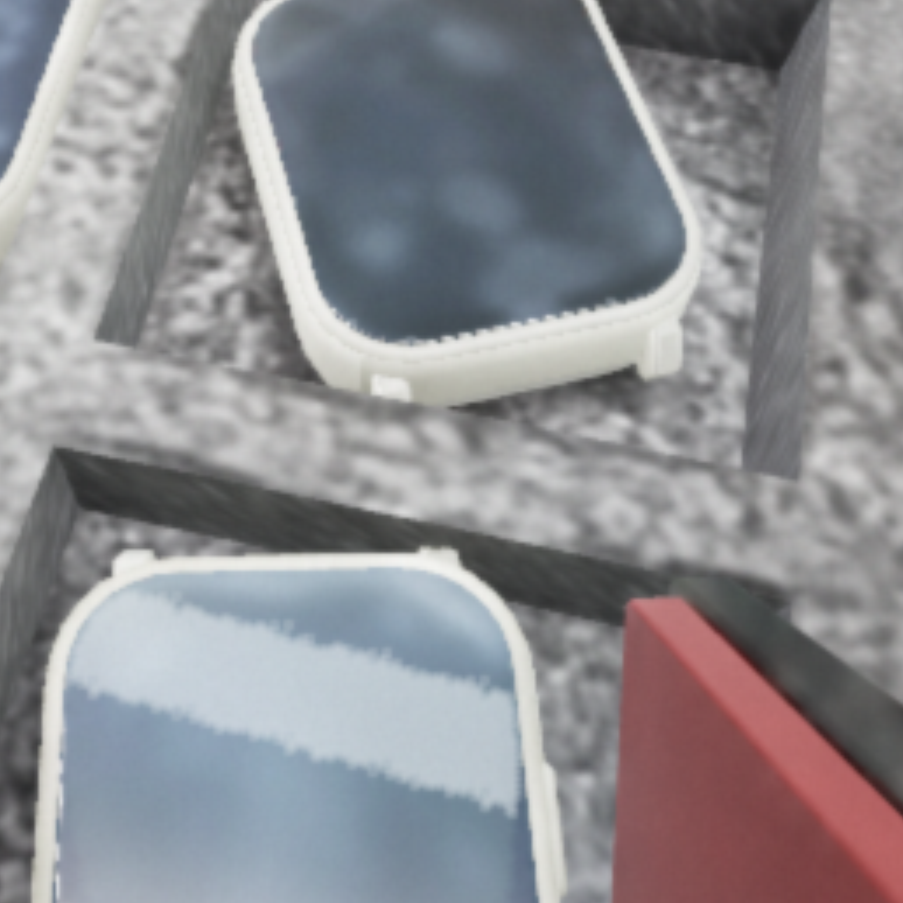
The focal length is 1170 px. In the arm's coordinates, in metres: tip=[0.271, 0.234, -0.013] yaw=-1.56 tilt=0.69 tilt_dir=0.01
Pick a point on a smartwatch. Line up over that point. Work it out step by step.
Smartwatch: pixel (376, 757)
Where the gripper would land: (290, 817)
Error right in the picture ≈ 0.006 m
Error up in the picture ≈ 0.004 m
Picture right, in the arm's axes = (cos(yaw), sin(yaw)) = (cos(-1.56), sin(-1.56)) = (0.011, -1.000)
Picture up, in the arm's axes = (-sin(yaw), cos(yaw)) = (1.000, 0.011)
Move = error right × picture right + error up × picture up = 0.006 × (0.011, -1.000) + 0.004 × (1.000, 0.011) = (0.004, -0.006) m
Goal = tip + move = (0.271, 0.234) + (0.004, -0.006) = (0.275, 0.228) m
Length of the move = √(0.004² + (-0.006)²) = 0.007 m
Lined up before moving (within 0.02 m)? 0.007 < 0.02, so yes
